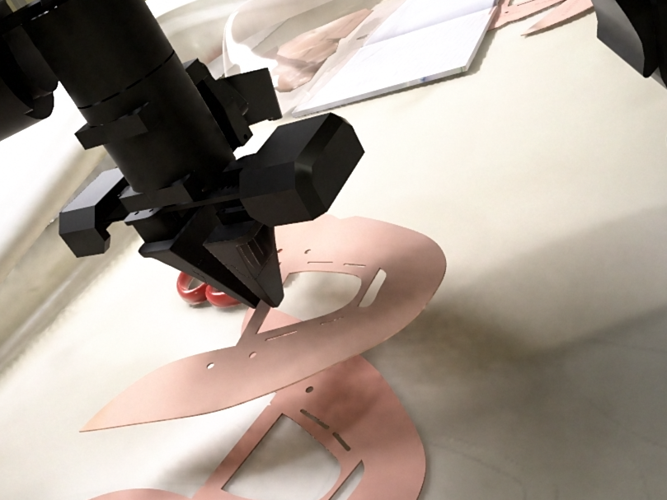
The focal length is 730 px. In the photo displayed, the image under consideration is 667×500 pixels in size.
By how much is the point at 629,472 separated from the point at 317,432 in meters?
0.16

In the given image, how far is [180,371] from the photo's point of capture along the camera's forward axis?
419mm

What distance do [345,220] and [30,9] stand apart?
0.22 metres

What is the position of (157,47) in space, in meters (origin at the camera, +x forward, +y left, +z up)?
(0.346, 0.085, 0.097)

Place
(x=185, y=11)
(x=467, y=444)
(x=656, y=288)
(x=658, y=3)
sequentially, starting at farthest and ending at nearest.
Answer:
(x=185, y=11), (x=656, y=288), (x=467, y=444), (x=658, y=3)

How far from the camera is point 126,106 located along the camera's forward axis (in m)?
0.34

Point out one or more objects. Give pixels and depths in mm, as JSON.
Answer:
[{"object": "open notebook", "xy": [415, 46], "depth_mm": 827}]

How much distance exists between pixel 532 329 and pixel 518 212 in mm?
119

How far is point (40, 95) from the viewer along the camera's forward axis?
0.36 meters

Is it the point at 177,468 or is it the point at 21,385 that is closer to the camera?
the point at 177,468

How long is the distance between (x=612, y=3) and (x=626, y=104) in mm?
241

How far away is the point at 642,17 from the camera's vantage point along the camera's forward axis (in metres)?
0.32

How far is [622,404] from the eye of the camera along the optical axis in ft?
1.10

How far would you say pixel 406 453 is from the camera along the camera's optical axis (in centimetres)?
35.9

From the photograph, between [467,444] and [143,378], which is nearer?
[467,444]

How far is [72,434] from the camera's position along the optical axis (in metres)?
0.48

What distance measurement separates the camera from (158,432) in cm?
45.1

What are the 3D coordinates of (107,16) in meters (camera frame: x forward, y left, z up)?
(0.326, 0.103, 0.106)
